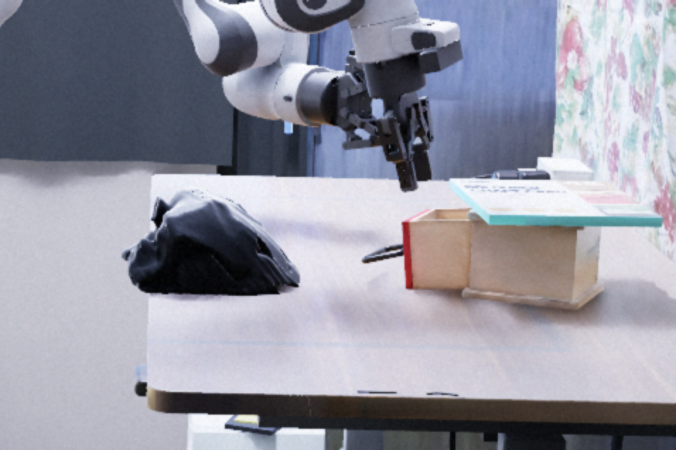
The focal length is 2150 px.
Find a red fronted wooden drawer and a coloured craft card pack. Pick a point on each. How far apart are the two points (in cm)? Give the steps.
Red fronted wooden drawer: at (447, 266), depth ≈ 276.9 cm
Coloured craft card pack: at (593, 194), depth ≈ 279.7 cm
Gap in the image plane ≈ 21.6 cm
Depth gap = 279.7 − 276.9 = 2.8 cm
Total distance = √(gap in the image plane² + depth gap²) = √(21.6² + 2.8²) = 21.8 cm
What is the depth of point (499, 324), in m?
2.603
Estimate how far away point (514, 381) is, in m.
2.330
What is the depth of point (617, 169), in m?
3.423
